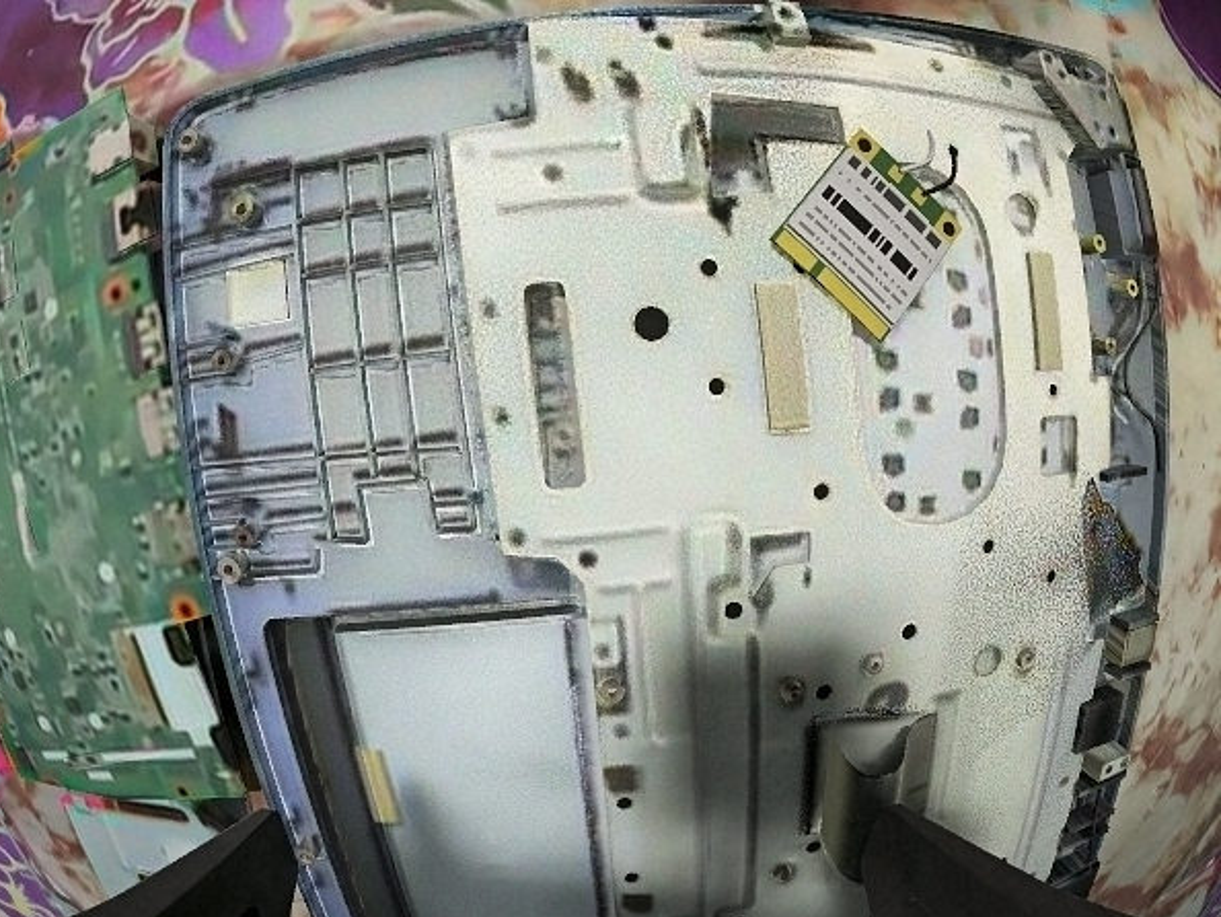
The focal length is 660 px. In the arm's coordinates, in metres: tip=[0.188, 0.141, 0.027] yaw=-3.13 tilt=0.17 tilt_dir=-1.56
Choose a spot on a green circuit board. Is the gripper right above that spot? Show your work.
Green circuit board: at (15, 529)
Where the gripper would land: (577, 718)
Error right in the picture ≈ -0.141 m
Error up in the picture ≈ 0.037 m
Picture right, in the arm's axes = (cos(yaw), sin(yaw)) = (cos(-3.13), sin(-3.13)) = (-1.000, -0.012)
Picture up, in the arm's axes = (-sin(yaw), cos(yaw)) = (0.012, -1.000)
Move = error right × picture right + error up × picture up = -0.141 × (-1.000, -0.012) + 0.037 × (0.012, -1.000) = (0.141, -0.035) m
Goal = tip + move = (0.188, 0.141) + (0.141, -0.035) = (0.329, 0.106) m
Distance to move = √(0.141² + (-0.035)²) = 0.145 m
Lined up (within 0.02 m)? 0.145 ≥ 0.02, so no
